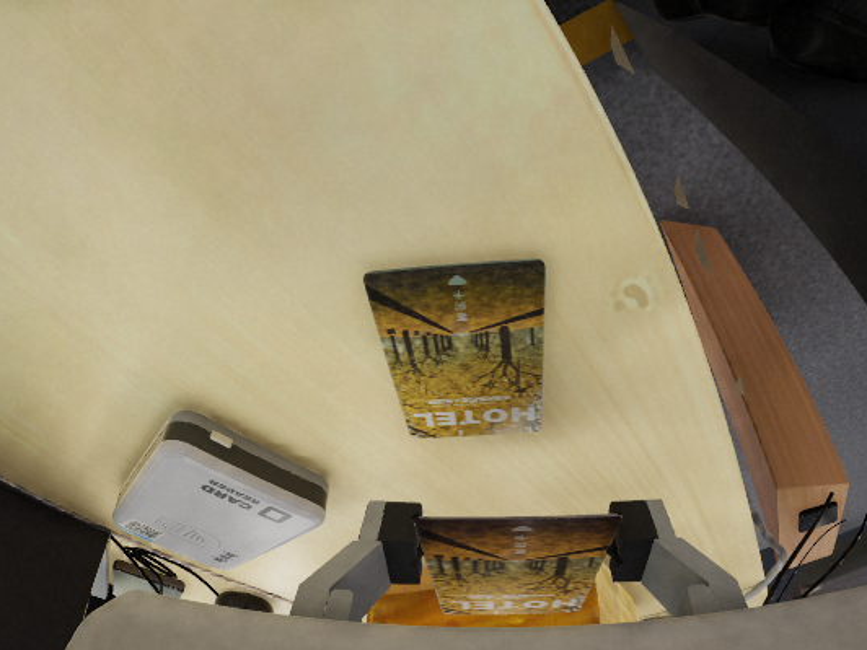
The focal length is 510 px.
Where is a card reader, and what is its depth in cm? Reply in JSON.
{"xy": [232, 504], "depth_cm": 20.8}
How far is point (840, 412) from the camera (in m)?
1.50
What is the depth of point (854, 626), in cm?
8.2
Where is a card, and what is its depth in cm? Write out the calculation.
Pixel: (491, 354)
Edge pixels: (384, 354), (544, 344)
Apparent span = √((544 − 384)² + (354 − 344)²) = 160 px
Real span ≈ 5.4 cm
Depth = focal length × real span / apparent span = 510 × 5.4 / 160 = 17.2 cm
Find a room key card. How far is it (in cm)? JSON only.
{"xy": [519, 551], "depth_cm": 14.0}
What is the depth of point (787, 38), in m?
0.25
